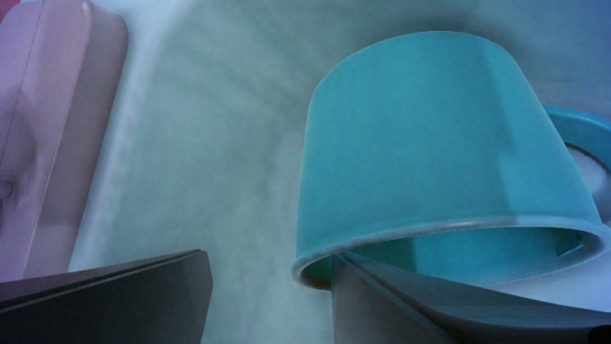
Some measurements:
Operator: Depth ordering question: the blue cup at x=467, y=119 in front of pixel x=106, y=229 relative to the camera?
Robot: Yes
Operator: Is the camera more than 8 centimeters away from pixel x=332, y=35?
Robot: Yes
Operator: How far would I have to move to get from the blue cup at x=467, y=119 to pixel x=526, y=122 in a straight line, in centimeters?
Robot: 1.0 centimeters
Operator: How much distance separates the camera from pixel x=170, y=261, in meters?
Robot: 0.069 meters
